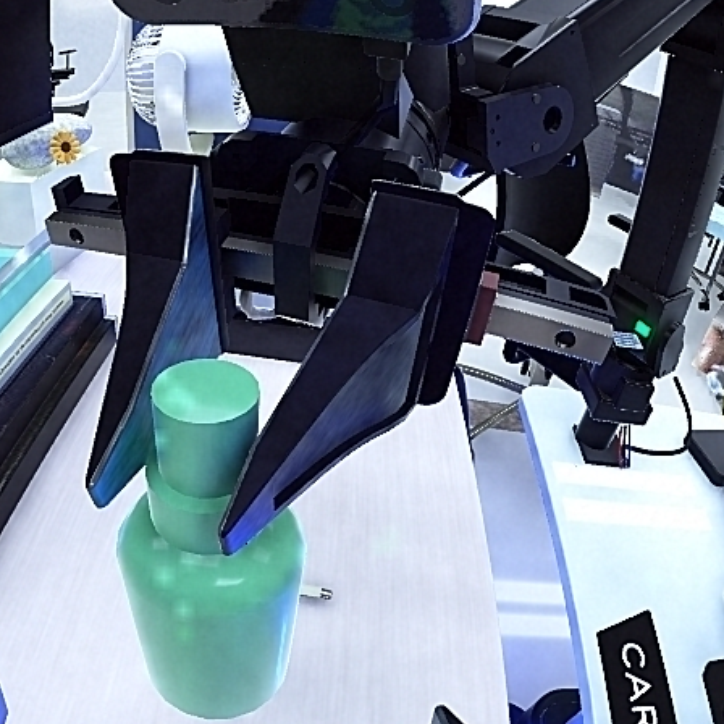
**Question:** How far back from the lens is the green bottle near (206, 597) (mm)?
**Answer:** 112

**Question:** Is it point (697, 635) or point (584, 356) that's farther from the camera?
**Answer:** point (697, 635)

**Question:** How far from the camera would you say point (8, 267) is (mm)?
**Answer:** 383

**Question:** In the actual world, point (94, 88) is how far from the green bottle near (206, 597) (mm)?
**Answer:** 848

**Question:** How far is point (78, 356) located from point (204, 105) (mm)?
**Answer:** 474

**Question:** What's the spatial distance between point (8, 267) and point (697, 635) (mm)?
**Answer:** 636

